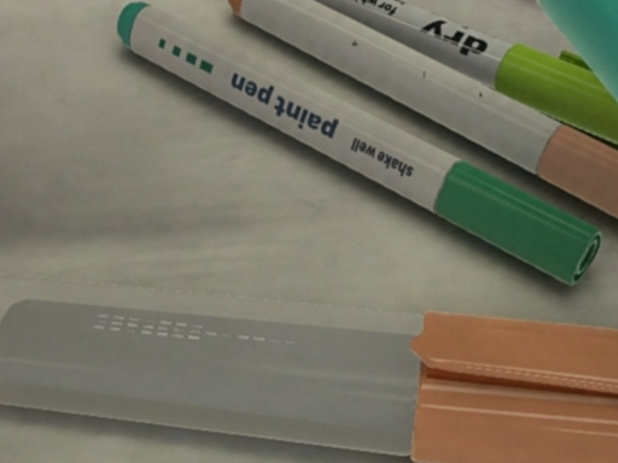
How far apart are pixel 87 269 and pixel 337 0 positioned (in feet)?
0.315

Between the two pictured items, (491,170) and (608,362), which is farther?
(491,170)

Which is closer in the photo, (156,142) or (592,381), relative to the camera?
(592,381)

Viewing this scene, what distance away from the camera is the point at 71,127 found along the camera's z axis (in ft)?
0.708

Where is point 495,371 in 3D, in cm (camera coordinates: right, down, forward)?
(2.8, 2.1, 14.5)

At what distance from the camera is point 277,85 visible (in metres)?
0.208

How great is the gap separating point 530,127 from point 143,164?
0.083 metres

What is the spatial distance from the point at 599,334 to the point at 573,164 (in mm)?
50

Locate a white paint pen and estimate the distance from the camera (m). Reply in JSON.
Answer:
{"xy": [192, 58], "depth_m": 0.219}

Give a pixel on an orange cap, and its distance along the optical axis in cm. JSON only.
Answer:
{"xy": [608, 381], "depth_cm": 14.3}

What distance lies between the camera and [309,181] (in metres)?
0.204

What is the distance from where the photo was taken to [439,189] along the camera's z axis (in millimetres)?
189

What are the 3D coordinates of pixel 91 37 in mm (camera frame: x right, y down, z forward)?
(-54, -48, 240)

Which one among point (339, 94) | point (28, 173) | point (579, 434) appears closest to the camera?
point (579, 434)

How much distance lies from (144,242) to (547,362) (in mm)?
84

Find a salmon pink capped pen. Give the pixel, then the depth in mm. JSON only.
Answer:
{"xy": [511, 134], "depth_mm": 201}

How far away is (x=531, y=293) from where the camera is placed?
0.597ft

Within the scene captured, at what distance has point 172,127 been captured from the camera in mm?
216

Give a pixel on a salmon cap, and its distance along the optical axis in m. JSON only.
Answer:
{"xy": [617, 183], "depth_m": 0.189}

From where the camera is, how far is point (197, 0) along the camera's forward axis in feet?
0.830

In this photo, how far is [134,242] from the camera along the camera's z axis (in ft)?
0.626
